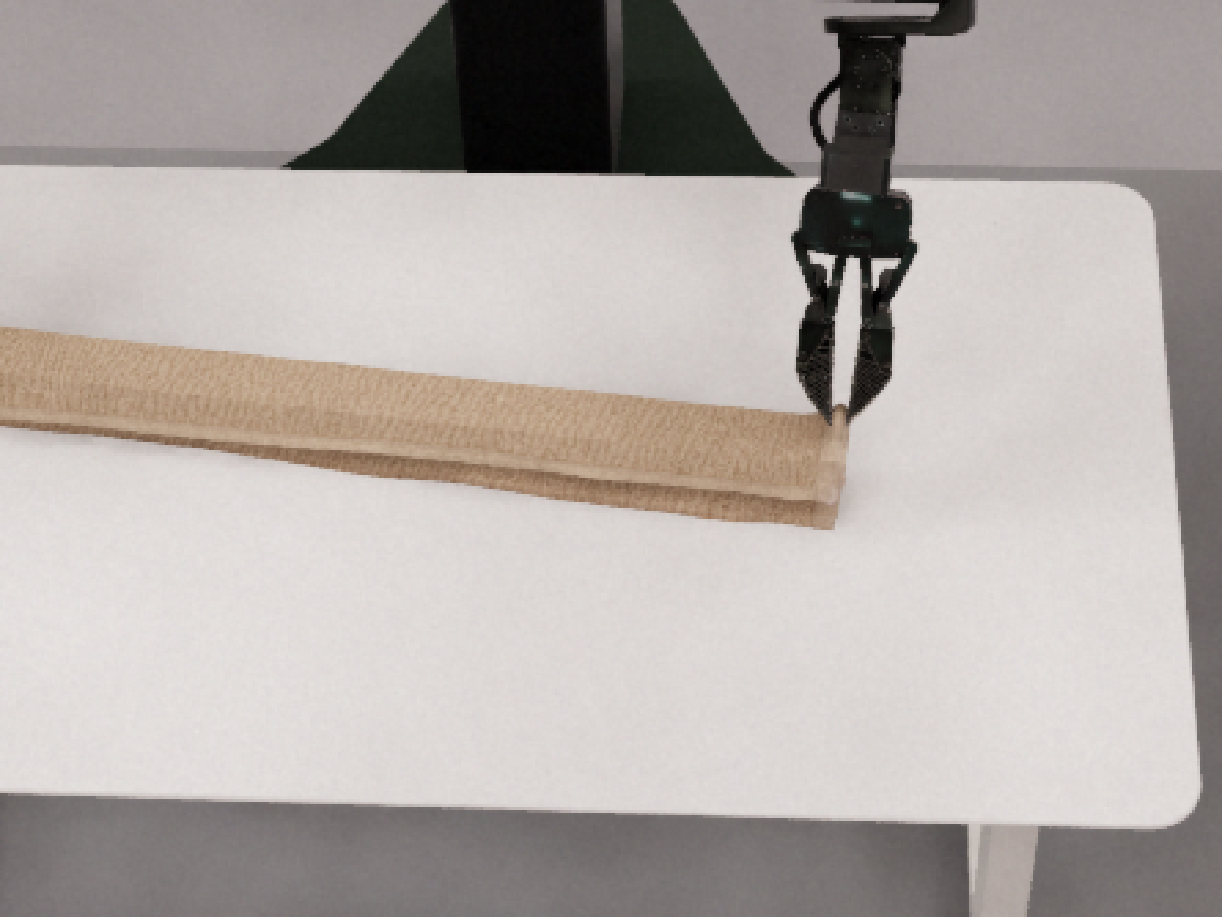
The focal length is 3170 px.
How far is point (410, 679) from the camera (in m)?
2.290
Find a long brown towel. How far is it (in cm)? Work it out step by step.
Location: (380, 432)
Edge pixels: (329, 469), (341, 362)
Size in pixels = sqrt((341 - 329)^2 + (469 - 362)^2) = 108 px
Physical size: about 8.2 cm
Distance from the camera = focal length * physical size / size in pixels = 3170 * 8.2 / 108 = 240.7 cm
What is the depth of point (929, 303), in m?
2.495
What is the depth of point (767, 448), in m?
2.351
